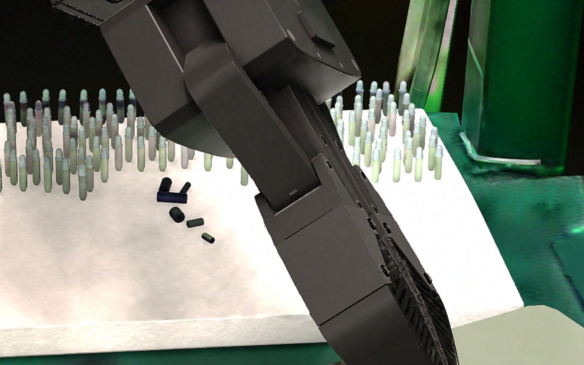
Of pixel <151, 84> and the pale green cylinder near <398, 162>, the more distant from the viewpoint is the pale green cylinder near <398, 162>.
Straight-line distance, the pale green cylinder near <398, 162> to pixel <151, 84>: 0.287 meters.
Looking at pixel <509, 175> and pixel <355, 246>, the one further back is pixel <509, 175>.
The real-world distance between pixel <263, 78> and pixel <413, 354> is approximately 0.101 meters.
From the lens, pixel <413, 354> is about 0.663 meters away.
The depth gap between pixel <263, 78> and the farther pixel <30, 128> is 0.290 meters.
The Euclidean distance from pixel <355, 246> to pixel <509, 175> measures 0.347 meters.
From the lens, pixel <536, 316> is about 0.807 meters away.
